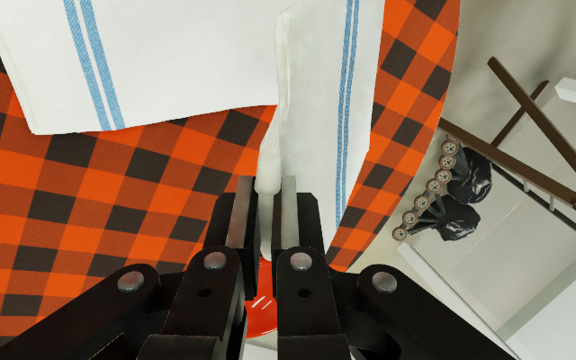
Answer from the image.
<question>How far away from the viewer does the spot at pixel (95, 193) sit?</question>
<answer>About 16 in from the camera.</answer>
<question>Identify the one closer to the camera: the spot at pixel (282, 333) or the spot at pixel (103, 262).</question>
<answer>The spot at pixel (282, 333), it seems.</answer>
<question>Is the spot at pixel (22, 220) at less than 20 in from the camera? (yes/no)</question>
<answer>Yes</answer>
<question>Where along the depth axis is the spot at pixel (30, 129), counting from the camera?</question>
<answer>Its depth is about 13 in.</answer>
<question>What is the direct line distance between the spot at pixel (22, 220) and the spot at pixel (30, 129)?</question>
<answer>Somewhere around 5 in.</answer>
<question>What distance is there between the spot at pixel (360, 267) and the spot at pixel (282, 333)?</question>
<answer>approx 73 in</answer>
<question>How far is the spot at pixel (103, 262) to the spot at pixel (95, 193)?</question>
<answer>Estimated: 4 in.</answer>
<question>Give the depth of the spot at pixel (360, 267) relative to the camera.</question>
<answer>Estimated at 72 in.</answer>
